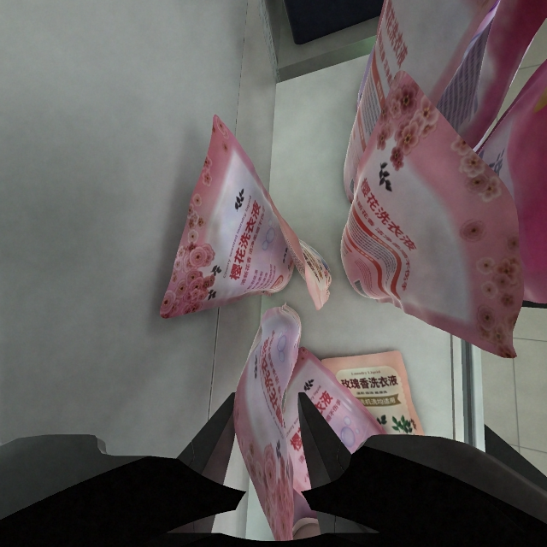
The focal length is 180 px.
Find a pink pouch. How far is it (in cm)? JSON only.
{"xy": [436, 262], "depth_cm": 9.9}
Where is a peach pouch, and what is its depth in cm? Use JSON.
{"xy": [377, 373], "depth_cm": 23.8}
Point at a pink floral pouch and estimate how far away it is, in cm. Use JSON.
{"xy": [273, 456], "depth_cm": 11.6}
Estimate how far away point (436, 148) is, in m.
0.080
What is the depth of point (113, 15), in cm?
9.0
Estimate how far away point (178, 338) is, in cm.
13.8
